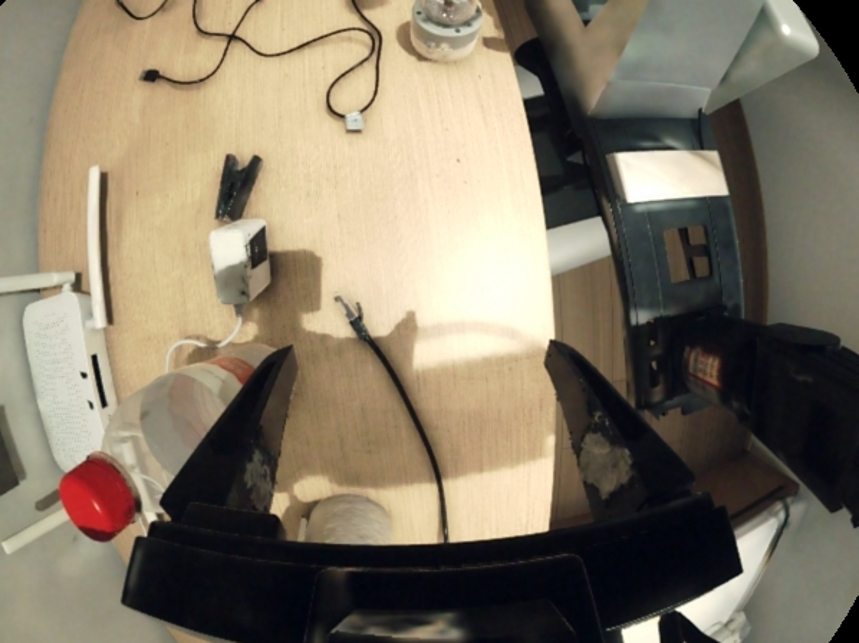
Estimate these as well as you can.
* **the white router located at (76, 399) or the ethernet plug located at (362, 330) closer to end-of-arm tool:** the ethernet plug
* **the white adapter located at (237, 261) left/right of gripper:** left
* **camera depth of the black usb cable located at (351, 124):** 24.8 cm
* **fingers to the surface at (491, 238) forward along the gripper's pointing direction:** 17.1 cm
